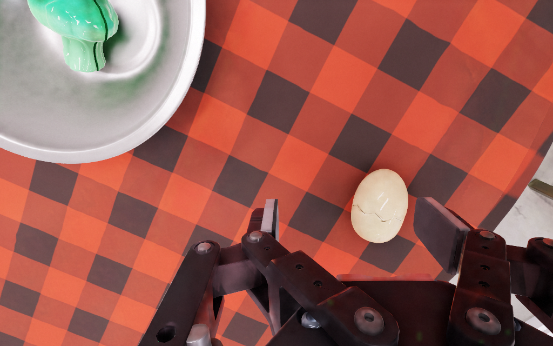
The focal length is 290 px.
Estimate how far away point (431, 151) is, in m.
0.26
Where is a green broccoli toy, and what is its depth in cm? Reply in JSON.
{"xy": [62, 19], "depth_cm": 18.9}
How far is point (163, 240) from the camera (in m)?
0.30
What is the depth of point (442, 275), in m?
0.30
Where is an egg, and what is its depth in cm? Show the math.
Position in the image: (371, 193)
Endpoints: (376, 214), (393, 171)
Span in the image = √((393 − 376)² + (214 − 171)²) = 46 px
Physical span ≈ 3.8 cm
Depth = focal length × physical span / span in the image = 290 × 3.8 / 46 = 24.0 cm
